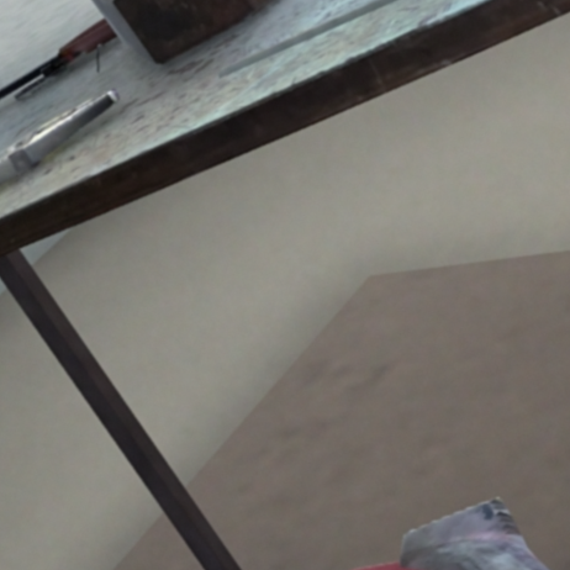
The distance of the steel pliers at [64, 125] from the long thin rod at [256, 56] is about 0.1 m.
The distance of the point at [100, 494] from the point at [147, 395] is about 0.3 m.
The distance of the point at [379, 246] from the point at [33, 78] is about 1.8 m.
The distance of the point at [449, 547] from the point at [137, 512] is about 1.3 m.
